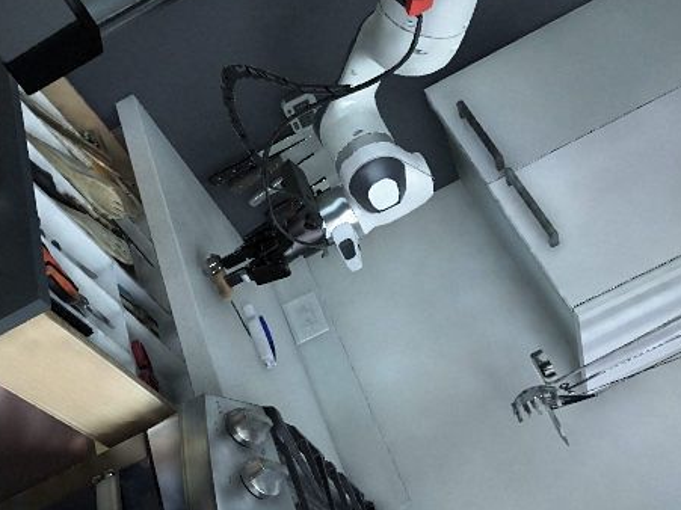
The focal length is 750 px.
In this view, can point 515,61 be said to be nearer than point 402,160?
No

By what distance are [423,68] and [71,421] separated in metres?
0.606

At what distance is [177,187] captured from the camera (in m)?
1.320

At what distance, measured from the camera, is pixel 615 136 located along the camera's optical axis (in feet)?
4.537

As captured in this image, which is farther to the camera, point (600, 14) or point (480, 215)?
point (480, 215)

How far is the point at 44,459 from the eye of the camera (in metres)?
1.012

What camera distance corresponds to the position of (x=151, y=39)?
130.4cm

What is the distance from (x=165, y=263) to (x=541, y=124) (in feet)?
2.514

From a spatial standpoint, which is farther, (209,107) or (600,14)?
(600,14)

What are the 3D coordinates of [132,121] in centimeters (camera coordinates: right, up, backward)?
(-36.5, 23.4, -131.4)

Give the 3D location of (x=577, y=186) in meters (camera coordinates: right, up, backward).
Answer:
(0.415, 0.120, -1.351)

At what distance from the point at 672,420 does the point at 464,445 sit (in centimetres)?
38.3

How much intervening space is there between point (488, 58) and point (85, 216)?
0.896 metres

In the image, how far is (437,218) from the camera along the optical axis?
5.943 feet

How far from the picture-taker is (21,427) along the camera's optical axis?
3.456ft

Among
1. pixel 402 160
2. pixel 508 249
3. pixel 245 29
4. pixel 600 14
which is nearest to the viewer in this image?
pixel 402 160

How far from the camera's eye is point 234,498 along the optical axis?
0.811m

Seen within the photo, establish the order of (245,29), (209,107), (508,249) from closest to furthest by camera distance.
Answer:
1. (245,29)
2. (209,107)
3. (508,249)

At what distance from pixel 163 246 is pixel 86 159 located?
24.7cm

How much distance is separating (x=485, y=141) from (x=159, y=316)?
2.213 feet

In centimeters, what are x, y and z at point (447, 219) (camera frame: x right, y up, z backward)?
(25.2, 8.3, -180.0)

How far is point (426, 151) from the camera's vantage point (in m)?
1.738

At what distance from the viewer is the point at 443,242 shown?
176.9 centimetres
